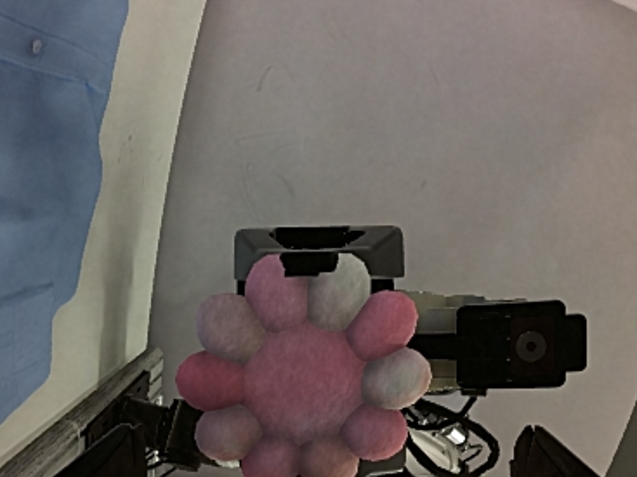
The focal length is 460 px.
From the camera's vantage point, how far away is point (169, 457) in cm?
49.3

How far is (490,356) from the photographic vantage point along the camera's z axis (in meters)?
0.167

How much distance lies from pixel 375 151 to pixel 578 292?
430mm

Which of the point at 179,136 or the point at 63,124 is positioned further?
the point at 179,136

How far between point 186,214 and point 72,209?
0.333 meters

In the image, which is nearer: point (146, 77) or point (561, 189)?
point (146, 77)

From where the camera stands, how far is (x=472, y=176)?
689 mm

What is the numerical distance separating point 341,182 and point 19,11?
519 millimetres

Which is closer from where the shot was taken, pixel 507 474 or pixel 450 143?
pixel 450 143

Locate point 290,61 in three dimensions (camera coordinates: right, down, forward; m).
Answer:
(-0.043, -0.279, 0.680)

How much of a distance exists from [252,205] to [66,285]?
0.358 m

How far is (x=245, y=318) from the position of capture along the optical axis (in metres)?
0.108

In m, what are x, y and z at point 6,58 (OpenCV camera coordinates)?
(-0.211, -0.123, 0.241)

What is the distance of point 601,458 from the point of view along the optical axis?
73.5 centimetres

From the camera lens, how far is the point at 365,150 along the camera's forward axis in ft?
2.264

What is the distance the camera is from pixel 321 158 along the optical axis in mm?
693

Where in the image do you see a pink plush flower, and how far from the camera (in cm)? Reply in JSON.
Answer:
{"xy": [266, 408], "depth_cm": 10.6}

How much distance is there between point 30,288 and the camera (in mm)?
322
